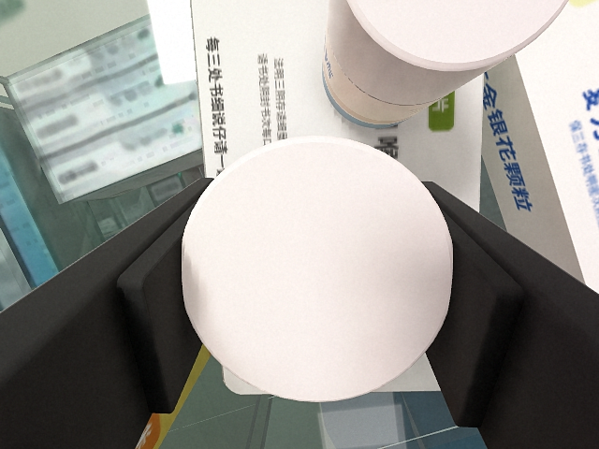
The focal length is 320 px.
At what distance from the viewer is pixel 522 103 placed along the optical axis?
0.121 m

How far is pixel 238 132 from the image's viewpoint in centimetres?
12.2

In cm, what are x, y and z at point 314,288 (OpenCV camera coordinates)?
(0.2, 0.9, 4.6)

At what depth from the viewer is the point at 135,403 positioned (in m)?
0.041

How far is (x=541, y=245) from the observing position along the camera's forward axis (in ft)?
0.471

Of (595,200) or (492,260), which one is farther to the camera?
(595,200)

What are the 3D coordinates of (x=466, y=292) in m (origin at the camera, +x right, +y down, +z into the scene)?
(0.021, 0.009, 0.041)

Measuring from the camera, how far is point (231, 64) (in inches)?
4.66

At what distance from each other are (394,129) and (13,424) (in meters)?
0.122

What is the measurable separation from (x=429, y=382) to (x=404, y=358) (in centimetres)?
10.5

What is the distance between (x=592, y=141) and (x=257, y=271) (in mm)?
140

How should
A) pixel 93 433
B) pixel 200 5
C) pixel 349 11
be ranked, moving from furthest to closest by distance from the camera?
1. pixel 200 5
2. pixel 349 11
3. pixel 93 433

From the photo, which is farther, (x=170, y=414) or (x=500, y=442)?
(x=170, y=414)

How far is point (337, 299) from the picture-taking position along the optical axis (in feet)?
0.152

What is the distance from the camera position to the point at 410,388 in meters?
0.134

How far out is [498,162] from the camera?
151 mm

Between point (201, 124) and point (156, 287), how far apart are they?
9.6 centimetres
